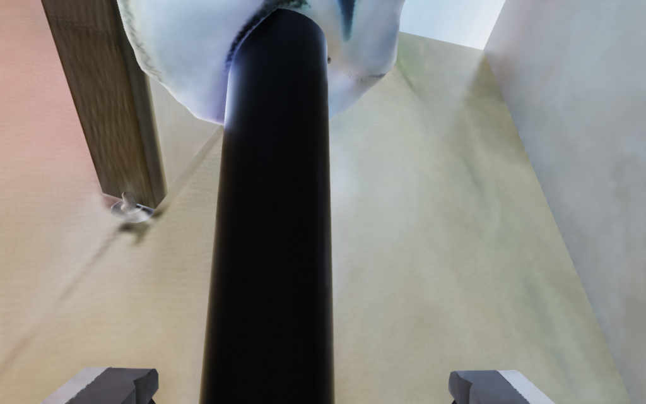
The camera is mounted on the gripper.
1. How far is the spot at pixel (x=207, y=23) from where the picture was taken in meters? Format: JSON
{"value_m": 0.097}
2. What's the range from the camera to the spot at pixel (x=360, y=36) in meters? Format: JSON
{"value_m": 0.167}
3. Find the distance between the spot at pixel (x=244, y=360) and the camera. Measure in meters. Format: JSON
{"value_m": 0.080}
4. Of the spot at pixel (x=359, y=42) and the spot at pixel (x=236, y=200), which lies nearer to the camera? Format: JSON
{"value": "spot at pixel (x=236, y=200)"}
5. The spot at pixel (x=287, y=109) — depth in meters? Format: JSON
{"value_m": 0.101}
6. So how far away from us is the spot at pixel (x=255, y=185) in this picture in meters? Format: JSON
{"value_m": 0.093}
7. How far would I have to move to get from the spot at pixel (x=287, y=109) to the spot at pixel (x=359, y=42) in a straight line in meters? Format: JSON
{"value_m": 0.088}
